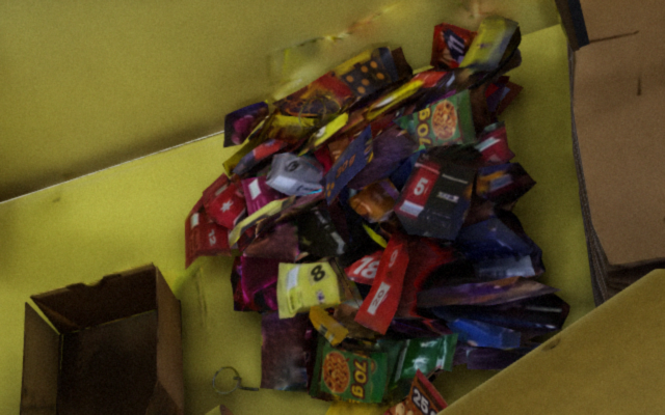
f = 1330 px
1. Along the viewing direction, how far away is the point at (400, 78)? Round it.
109 centimetres
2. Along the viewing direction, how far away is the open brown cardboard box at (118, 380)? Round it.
106 centimetres
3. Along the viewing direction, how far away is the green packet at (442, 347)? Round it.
94 centimetres
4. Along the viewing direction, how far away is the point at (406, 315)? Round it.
95 centimetres
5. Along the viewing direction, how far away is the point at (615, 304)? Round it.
39 centimetres
